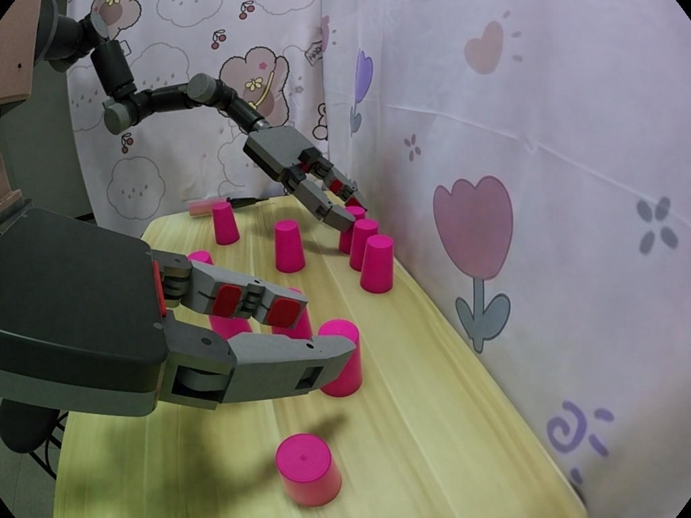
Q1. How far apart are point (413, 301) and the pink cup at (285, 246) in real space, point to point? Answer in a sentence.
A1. The distance from point (413, 301) to the pink cup at (285, 246) is 23.9cm.

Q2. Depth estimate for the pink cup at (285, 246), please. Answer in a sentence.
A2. Along the camera's viewing axis, the pink cup at (285, 246) is 50.1cm out.

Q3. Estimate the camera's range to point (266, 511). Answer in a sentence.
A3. Point (266, 511) lies at roughly 19.6cm from the camera.

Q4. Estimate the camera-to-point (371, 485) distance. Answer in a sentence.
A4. In this image, the depth of point (371, 485) is roughly 22.5cm.

